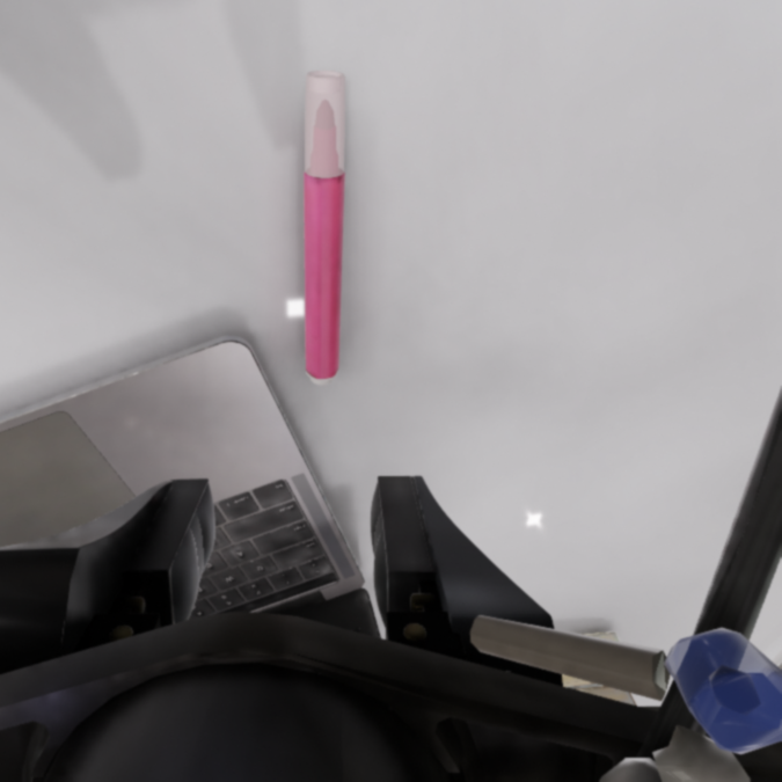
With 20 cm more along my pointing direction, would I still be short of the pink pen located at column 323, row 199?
nope
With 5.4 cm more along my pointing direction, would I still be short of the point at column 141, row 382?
yep
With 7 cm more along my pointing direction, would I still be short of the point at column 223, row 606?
yep
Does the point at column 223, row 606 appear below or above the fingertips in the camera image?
below
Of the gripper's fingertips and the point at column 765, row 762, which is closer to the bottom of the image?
the point at column 765, row 762
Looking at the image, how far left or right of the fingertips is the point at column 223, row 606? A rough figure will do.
left 6 cm
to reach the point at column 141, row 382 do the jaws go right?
nope
